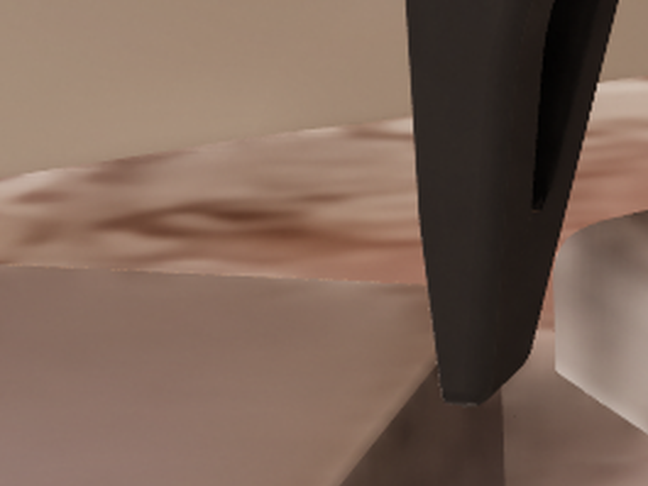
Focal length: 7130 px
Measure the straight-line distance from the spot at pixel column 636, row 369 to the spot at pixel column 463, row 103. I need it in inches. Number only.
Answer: 1.8
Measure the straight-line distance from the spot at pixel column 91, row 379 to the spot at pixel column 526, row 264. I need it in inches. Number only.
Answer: 1.7
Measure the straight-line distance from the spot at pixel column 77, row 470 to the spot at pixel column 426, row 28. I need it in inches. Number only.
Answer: 2.0
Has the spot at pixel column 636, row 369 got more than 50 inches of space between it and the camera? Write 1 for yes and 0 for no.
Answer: 0
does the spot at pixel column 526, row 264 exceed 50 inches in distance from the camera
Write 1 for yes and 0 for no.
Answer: 0
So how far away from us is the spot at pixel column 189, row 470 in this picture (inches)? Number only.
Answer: 21.9
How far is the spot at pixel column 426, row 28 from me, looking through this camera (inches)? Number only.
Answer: 20.9
